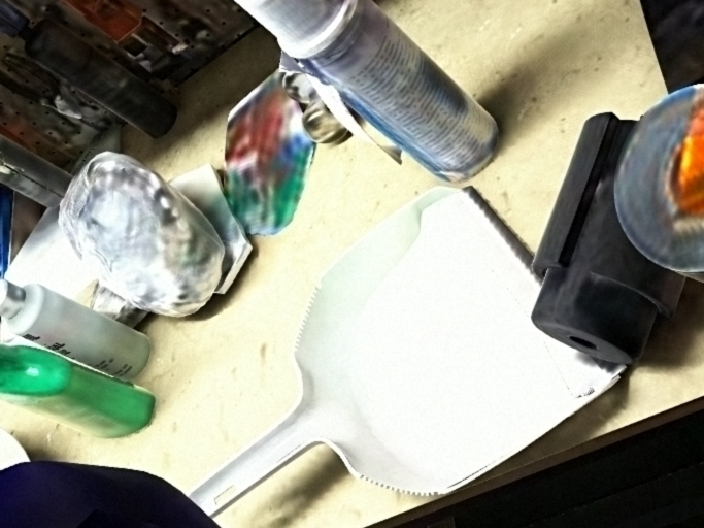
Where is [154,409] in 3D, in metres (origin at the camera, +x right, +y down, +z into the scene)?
(-0.195, 0.143, 0.942)

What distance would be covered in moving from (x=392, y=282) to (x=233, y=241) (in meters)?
0.202

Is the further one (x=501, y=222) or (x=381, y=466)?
(x=501, y=222)

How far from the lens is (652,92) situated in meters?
0.728

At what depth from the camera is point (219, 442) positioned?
866mm

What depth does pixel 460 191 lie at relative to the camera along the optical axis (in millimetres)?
799

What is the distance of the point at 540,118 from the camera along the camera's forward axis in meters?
0.786

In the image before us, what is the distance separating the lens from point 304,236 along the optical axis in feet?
2.979

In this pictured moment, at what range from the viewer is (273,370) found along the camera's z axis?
0.860 m

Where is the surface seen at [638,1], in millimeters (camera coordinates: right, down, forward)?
(229, -210, 772)

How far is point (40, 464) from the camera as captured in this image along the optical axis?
25.2 centimetres

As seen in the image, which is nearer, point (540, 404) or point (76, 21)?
point (540, 404)

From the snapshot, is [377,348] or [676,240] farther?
[377,348]

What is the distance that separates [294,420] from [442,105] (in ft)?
0.888

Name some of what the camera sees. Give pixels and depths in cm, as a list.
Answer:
- crumpled clear plastic bag (145,219): 86.8 cm
- spray can (377,85): 70.7 cm
- white dustpan (368,359): 79.4 cm

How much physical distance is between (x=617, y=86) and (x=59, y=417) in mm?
589

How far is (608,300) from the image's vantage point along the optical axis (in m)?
0.597

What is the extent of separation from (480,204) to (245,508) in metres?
0.320
